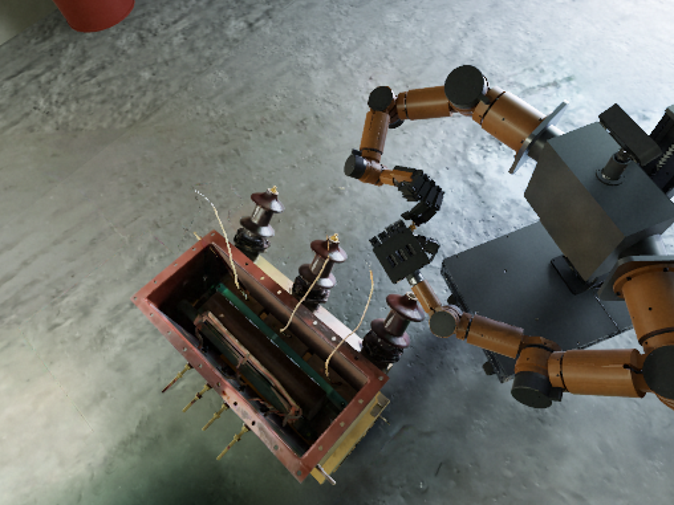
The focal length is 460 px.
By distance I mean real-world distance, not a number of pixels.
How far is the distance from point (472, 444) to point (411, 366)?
416mm

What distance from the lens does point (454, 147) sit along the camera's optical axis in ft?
8.941

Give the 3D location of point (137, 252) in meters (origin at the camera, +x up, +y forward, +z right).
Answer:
(0.000, 2.633, -1.149)

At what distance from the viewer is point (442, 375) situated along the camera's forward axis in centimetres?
212.3

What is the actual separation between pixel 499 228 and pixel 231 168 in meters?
1.624

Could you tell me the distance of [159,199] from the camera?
9.172 ft

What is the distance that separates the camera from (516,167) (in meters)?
1.432

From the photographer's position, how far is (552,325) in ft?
5.803

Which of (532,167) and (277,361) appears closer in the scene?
(277,361)

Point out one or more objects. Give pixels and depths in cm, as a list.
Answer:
- brown insulator [338,255]: 152.1 cm

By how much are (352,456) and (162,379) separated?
100.1 centimetres

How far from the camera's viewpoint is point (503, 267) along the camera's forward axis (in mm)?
1903

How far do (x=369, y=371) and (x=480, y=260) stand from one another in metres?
0.821

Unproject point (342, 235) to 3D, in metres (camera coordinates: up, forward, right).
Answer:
(0.096, 2.530, 0.033)

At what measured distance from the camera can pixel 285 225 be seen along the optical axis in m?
2.603

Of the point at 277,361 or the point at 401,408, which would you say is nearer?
the point at 277,361

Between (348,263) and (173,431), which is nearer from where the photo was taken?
(173,431)

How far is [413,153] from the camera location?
9.001ft
